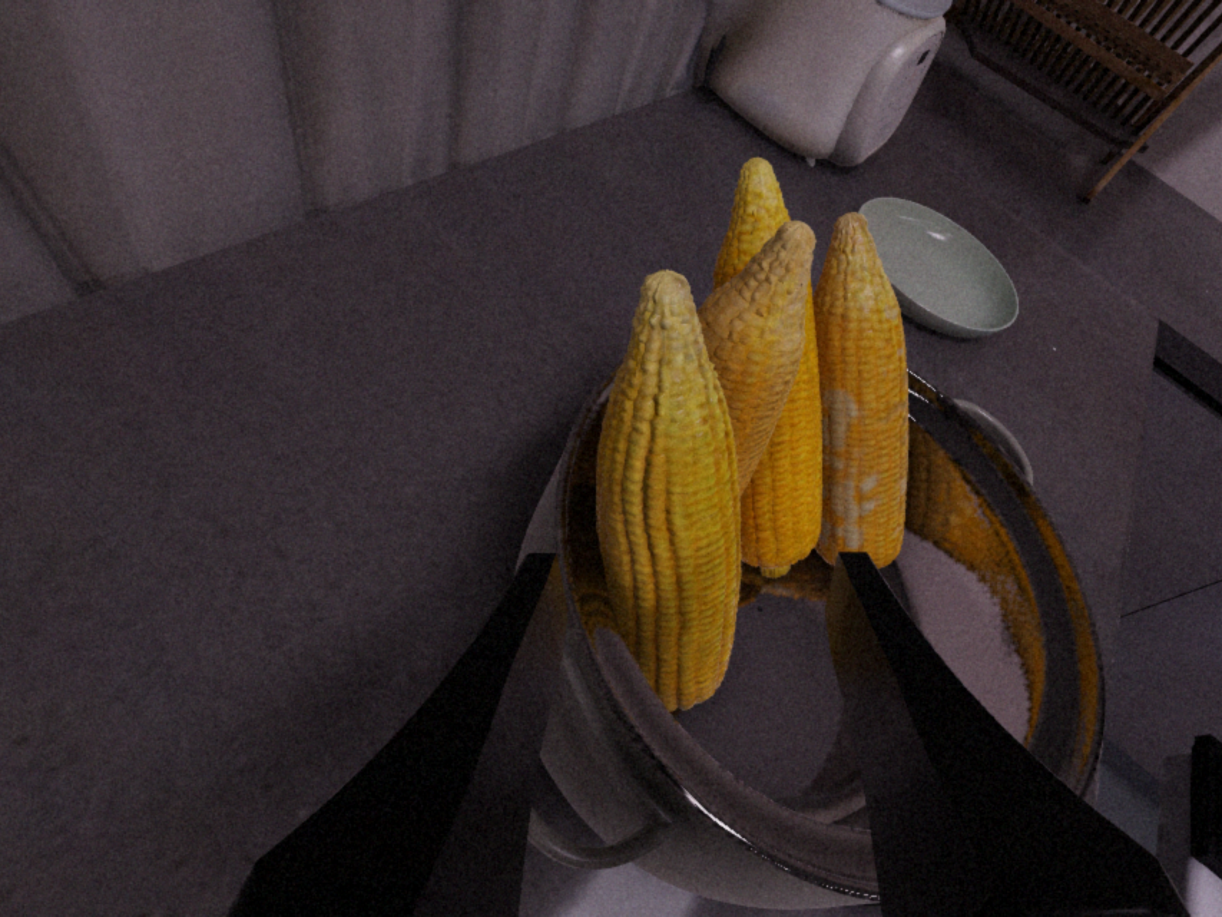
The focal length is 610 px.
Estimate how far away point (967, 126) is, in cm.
97.8
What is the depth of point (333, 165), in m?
0.409
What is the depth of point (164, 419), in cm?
31.4
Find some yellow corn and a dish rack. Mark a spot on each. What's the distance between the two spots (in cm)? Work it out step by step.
Yellow corn: pixel (689, 576), depth: about 20.4 cm
Dish rack: pixel (986, 39), depth: about 109.1 cm
Gap in the image plane: about 95.7 cm
Depth gap = 109.1 - 20.4 = 88.7 cm
Distance = sqrt(gap in the image plane^2 + depth gap^2) = sqrt(95.7^2 + 88.7^2) = 130.5 cm
